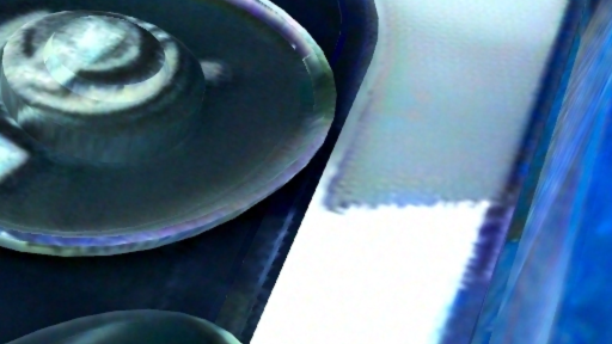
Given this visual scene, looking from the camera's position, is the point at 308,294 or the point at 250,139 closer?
the point at 308,294

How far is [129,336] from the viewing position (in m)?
0.147

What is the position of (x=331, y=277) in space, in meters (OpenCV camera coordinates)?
(0.005, 0.019, 0.191)

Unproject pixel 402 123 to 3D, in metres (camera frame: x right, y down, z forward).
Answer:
(0.020, -0.010, 0.223)

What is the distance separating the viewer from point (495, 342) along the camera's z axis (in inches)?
7.51

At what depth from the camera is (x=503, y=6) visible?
0.256 metres

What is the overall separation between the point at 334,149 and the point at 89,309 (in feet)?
0.201

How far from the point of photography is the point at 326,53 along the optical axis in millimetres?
236

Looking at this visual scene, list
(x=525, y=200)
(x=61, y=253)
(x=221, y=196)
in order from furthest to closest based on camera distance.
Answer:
(x=525, y=200) → (x=221, y=196) → (x=61, y=253)

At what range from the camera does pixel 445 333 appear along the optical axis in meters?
0.184

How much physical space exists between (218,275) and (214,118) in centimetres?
3.7

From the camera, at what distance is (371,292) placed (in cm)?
19.0

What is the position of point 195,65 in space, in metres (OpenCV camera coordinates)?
(-0.022, -0.021, 0.212)

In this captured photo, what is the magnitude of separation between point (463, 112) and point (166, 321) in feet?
0.321

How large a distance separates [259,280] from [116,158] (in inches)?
1.40

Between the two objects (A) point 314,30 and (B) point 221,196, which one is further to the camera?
(A) point 314,30

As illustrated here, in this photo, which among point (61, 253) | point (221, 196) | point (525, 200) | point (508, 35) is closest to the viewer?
point (61, 253)

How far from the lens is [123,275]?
0.612ft

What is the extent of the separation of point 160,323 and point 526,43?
12.9 centimetres

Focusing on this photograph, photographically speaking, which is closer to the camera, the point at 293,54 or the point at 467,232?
the point at 467,232

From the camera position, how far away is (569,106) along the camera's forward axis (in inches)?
9.16

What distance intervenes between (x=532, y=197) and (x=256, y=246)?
0.216 feet

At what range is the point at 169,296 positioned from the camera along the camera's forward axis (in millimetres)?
184
